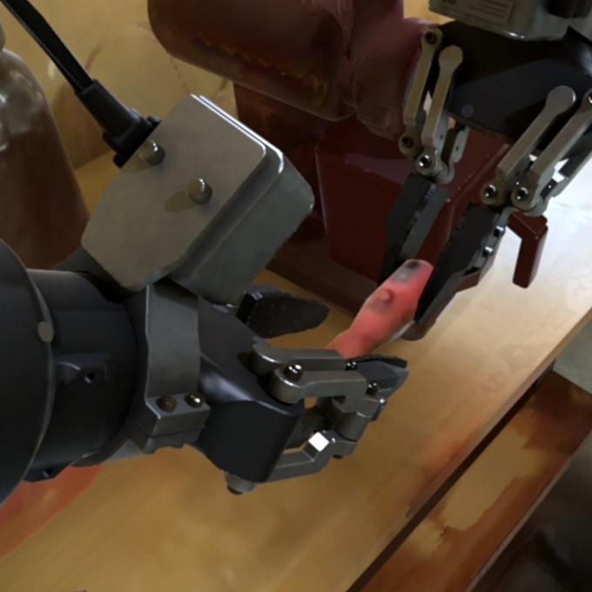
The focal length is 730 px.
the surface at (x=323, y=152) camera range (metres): 0.466
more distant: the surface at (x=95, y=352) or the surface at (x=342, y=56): surface at (x=342, y=56)
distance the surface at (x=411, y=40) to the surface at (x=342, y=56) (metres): 0.047
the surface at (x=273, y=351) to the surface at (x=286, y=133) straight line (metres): 0.319
